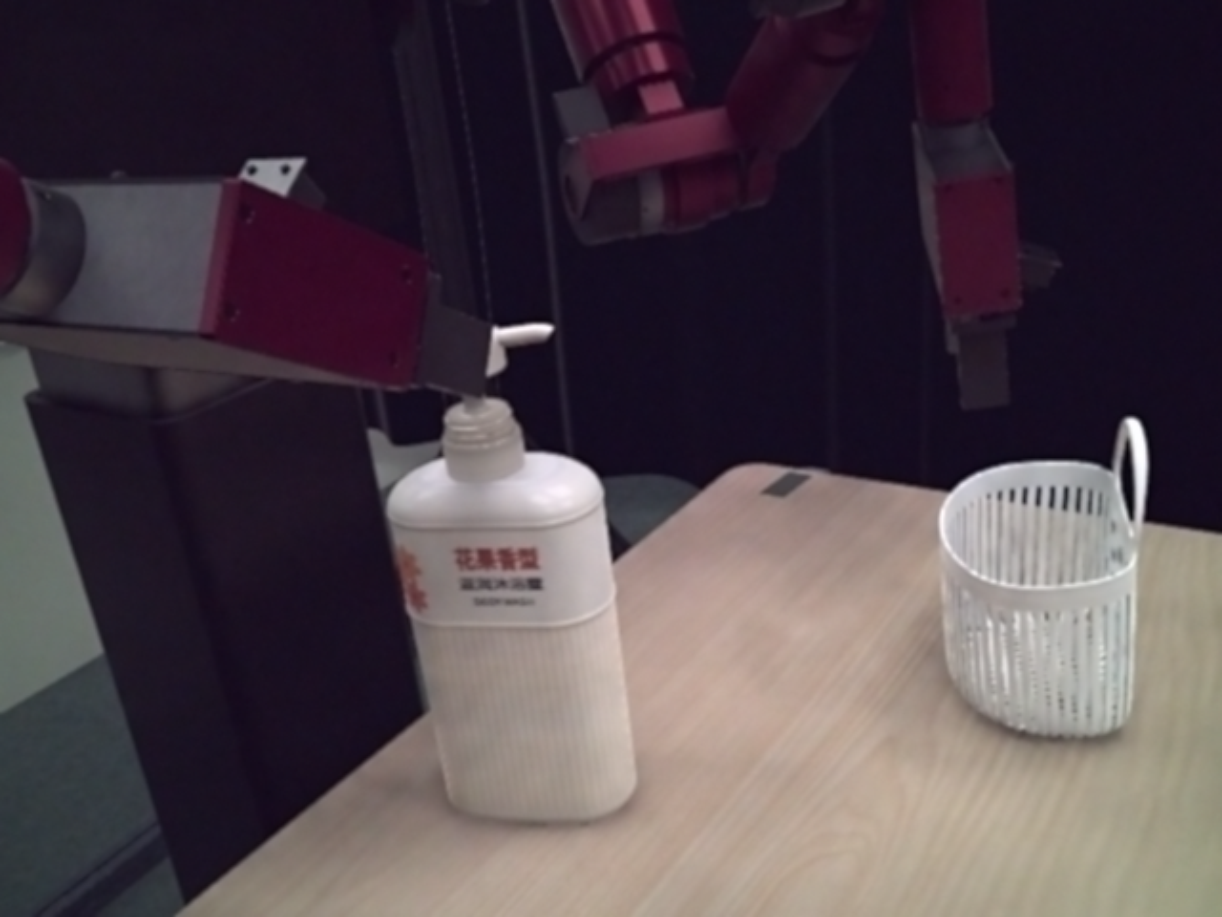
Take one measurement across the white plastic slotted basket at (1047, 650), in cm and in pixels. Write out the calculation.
True span ≈ 9.1 cm
Opposite edges: (941, 567), (1136, 580)
Span in the image = sqrt((1136 - 941)^2 + (580 - 567)^2) = 195 px
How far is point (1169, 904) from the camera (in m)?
0.51
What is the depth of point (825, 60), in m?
0.77
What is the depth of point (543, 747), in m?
0.59
